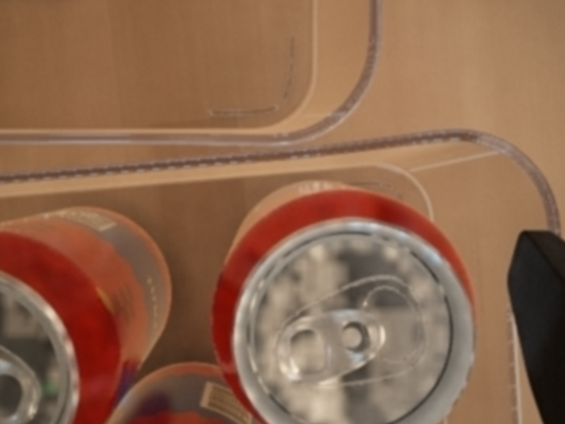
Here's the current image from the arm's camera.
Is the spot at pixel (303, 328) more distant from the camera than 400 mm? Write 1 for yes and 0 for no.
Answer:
0
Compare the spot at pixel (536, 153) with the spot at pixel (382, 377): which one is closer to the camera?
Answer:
the spot at pixel (382, 377)
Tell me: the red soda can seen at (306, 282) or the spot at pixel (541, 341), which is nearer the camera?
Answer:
the spot at pixel (541, 341)
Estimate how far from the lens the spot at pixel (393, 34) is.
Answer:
273 mm
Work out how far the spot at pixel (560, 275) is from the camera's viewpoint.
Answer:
81 mm
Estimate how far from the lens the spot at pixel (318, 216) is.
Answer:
158 mm
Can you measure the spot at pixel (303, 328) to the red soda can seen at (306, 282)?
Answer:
10 mm
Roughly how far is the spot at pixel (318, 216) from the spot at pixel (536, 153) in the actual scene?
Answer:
153 mm
